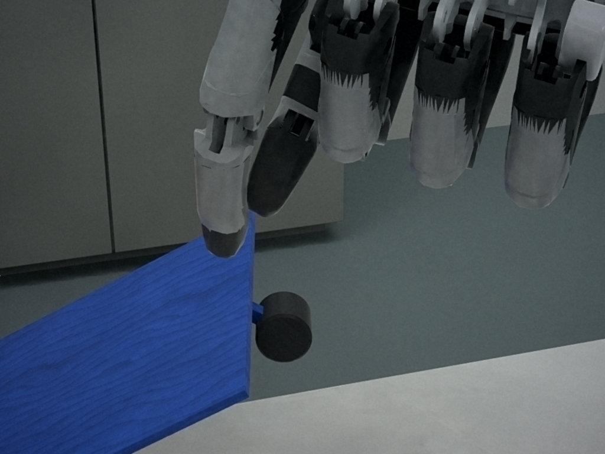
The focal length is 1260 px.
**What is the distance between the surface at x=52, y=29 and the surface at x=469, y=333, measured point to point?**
0.87 meters

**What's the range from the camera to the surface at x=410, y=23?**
0.31 meters

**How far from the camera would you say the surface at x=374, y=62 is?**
0.26 meters

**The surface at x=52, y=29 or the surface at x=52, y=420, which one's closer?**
The surface at x=52, y=420

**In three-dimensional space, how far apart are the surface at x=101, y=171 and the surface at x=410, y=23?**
1.98 meters

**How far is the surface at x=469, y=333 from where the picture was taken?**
2.14 meters

